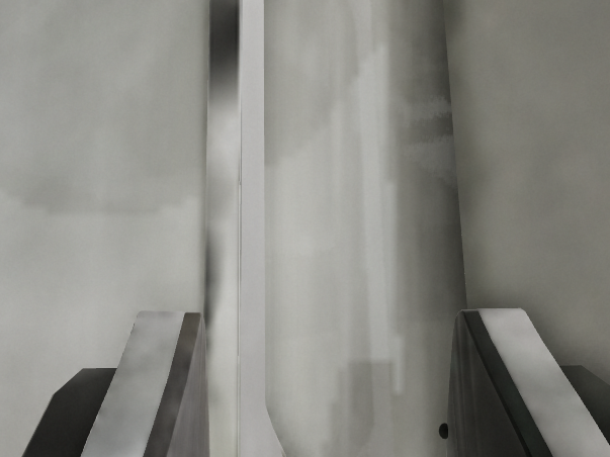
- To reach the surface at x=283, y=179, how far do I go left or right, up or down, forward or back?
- Left by 4 mm; up by 2 mm; forward by 74 mm.
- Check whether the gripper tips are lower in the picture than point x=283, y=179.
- Yes.
